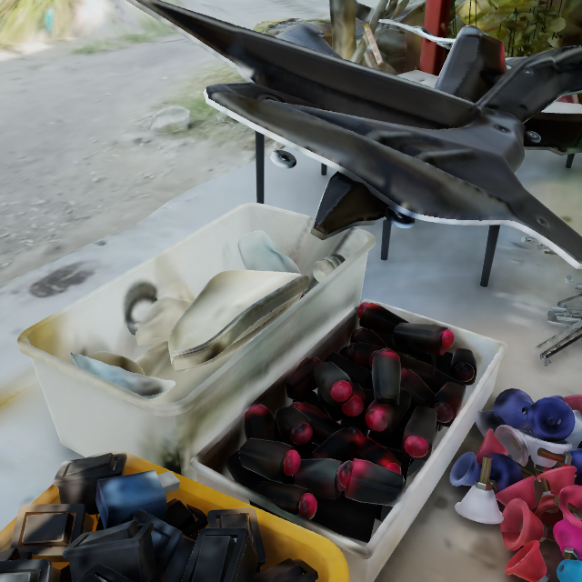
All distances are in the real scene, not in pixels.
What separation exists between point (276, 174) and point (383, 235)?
0.24 m

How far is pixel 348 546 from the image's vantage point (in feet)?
0.95

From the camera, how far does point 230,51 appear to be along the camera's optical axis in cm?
55.8

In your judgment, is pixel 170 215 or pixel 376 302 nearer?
pixel 376 302

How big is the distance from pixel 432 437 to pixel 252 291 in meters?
0.14

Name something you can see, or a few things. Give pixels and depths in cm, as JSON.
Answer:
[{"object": "black motorcycle panel", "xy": [471, 161], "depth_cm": 53.9}, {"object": "black tapered cylinder", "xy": [383, 358], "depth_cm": 37.9}]

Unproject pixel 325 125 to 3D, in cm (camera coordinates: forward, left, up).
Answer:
(50.6, -2.6, 12.7)

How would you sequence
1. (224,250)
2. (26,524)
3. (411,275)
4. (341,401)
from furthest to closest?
(411,275) > (224,250) > (341,401) > (26,524)

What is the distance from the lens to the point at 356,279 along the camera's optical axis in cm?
46.8

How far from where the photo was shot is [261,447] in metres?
0.33

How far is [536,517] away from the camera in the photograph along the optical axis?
339 millimetres

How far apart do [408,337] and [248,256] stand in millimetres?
133

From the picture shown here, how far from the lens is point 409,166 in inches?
19.50

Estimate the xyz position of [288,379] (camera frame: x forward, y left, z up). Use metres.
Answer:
(0.397, 0.001, -0.054)

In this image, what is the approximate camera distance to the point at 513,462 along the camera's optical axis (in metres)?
0.37

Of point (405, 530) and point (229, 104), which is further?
point (229, 104)

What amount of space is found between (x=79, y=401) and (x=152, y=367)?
81 mm

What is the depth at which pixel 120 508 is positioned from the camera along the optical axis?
0.28m
